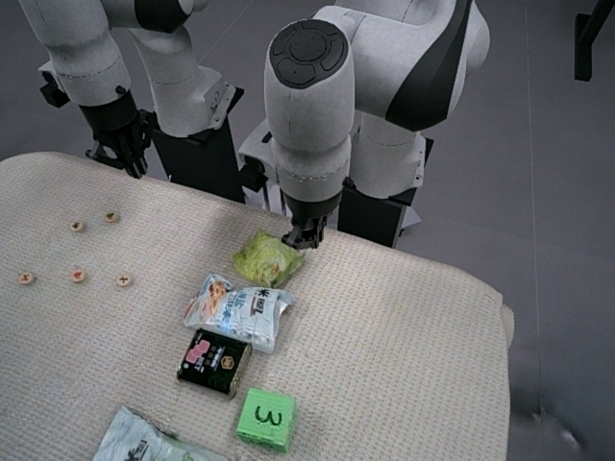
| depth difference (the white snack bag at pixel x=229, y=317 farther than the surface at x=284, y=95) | 0.376 m |
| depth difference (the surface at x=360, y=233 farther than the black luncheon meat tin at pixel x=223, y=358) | 0.363 m |
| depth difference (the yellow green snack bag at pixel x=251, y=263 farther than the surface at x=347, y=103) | 0.444 m |
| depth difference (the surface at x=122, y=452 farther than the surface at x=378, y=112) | 0.187 m |
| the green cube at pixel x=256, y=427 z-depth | 0.632 m |
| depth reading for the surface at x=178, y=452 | 0.654 m |
